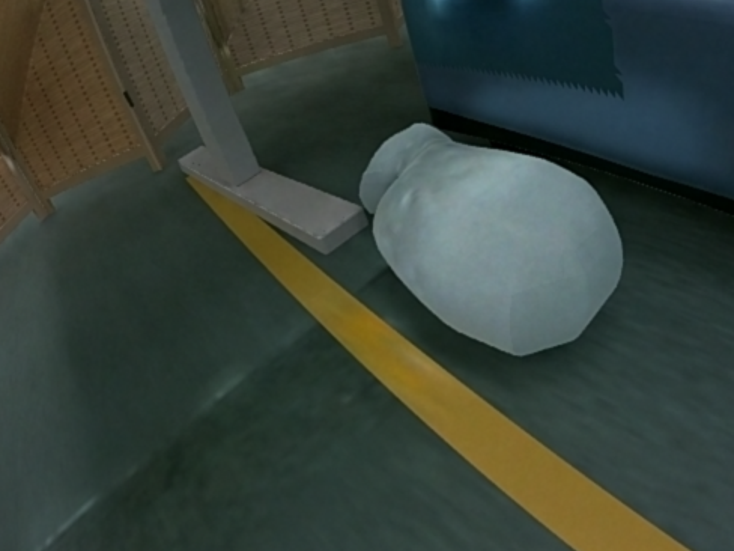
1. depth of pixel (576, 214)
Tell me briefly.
About 315 millimetres.
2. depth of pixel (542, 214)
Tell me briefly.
About 318 millimetres.
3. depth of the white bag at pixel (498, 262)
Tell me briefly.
About 318 millimetres.
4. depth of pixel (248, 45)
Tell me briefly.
About 1414 millimetres.
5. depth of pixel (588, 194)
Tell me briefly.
About 330 millimetres.
